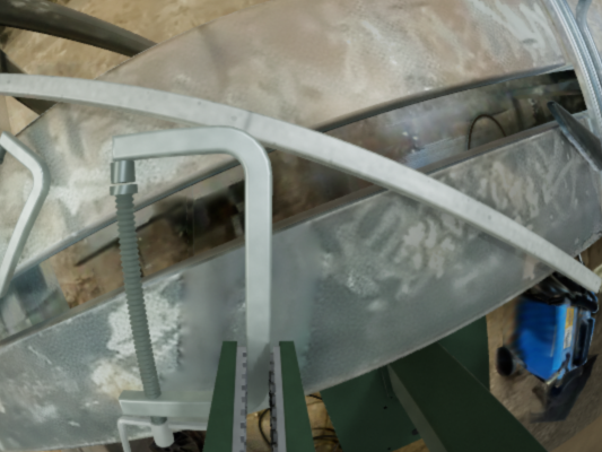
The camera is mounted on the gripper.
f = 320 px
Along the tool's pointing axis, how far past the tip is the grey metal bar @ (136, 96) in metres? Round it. 0.09 m
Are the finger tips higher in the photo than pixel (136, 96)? no
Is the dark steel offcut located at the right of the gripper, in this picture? yes
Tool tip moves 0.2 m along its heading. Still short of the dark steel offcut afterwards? no
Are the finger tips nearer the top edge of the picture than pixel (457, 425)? yes
